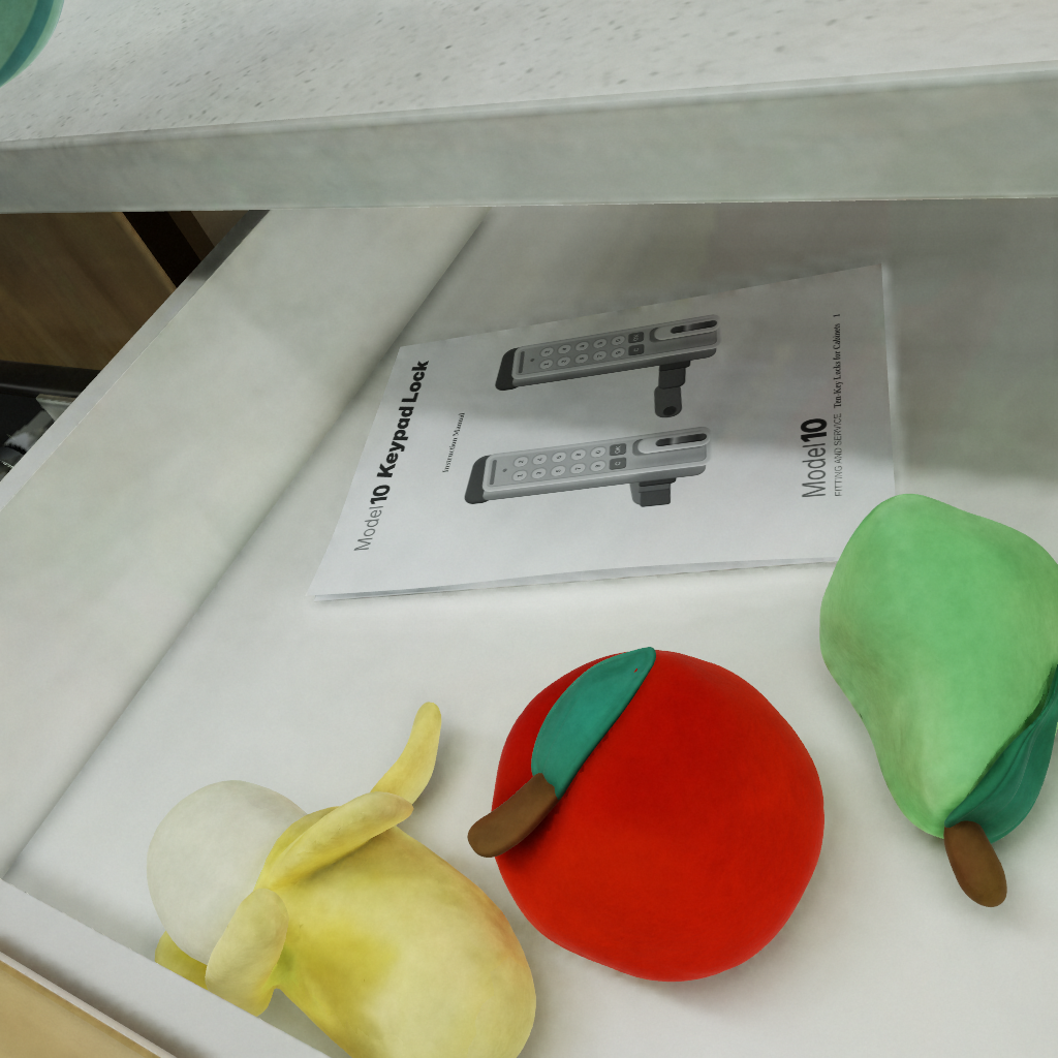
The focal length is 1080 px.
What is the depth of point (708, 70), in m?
0.25
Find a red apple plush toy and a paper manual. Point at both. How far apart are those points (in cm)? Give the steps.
Red apple plush toy: pixel (714, 804), depth ≈ 23.0 cm
Paper manual: pixel (497, 441), depth ≈ 43.4 cm
Gap across the image ≈ 10.7 cm
Depth gap = 43.4 - 23.0 = 20.4 cm
Total distance = √(gap across the image² + depth gap²) = √(10.7² + 20.4²) = 23.0 cm
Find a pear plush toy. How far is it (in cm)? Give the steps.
Location: (964, 769)
Edges: (938, 500), (938, 836)
Size in pixels = 836 - 500 = 336 px
Real size ≈ 8.0 cm
Distance from the camera = focal length · real size / size in pixels = 1080 · 8.0 / 336 = 25.7 cm
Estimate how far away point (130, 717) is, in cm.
40.8
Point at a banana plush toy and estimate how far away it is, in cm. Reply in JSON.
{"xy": [417, 940], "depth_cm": 25.7}
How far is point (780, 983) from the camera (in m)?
0.27
